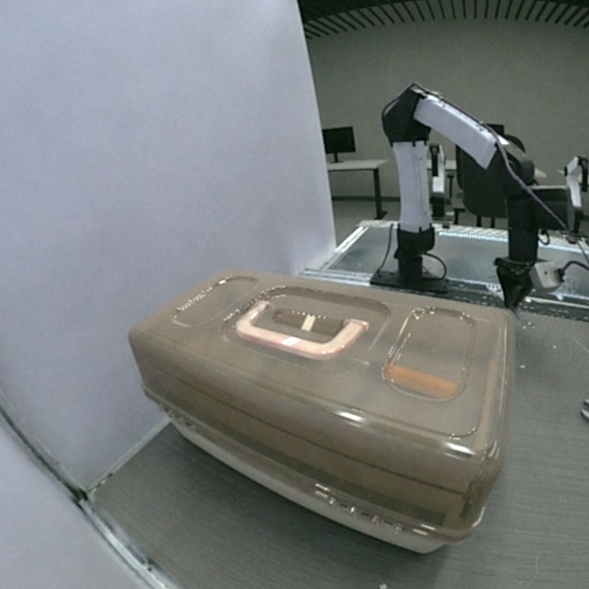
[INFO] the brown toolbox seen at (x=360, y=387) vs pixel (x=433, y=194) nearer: the brown toolbox seen at (x=360, y=387)
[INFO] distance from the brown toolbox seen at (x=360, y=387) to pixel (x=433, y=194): 120.9cm
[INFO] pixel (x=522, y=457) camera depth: 31.6cm
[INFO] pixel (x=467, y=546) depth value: 24.0cm
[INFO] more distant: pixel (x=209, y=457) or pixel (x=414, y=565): pixel (x=209, y=457)
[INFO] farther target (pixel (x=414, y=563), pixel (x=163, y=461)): pixel (x=163, y=461)
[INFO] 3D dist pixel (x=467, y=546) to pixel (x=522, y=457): 14.9cm
